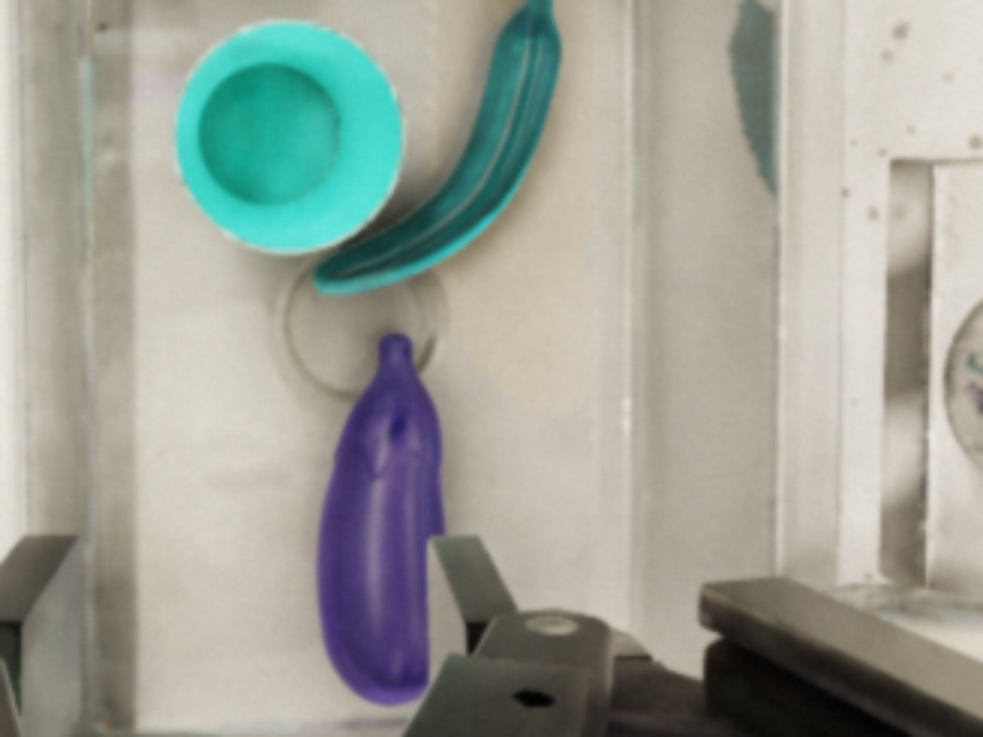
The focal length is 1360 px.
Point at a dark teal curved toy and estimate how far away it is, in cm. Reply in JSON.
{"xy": [539, 58], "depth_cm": 33.1}
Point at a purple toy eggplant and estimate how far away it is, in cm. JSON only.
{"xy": [380, 633], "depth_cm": 32.0}
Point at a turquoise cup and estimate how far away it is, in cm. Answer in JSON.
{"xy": [287, 136], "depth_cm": 34.1}
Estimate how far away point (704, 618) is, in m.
0.121
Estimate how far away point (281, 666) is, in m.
0.350
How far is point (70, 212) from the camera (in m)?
0.325
